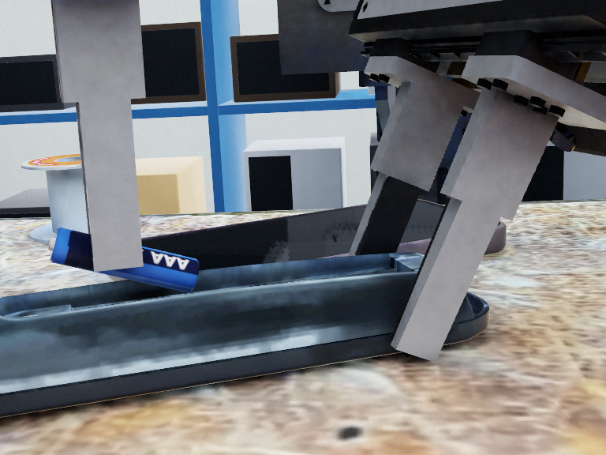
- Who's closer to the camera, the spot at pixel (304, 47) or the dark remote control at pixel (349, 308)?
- the dark remote control at pixel (349, 308)
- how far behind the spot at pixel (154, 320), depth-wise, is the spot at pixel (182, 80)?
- around 1.862 metres
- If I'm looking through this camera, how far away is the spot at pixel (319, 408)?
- around 0.218 metres
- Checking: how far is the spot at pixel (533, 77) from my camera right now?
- around 0.209 metres
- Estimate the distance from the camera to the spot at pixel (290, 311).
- around 0.237 metres
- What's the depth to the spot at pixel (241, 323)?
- around 0.232 metres
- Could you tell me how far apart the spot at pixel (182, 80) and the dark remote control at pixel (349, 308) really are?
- around 1.915 metres
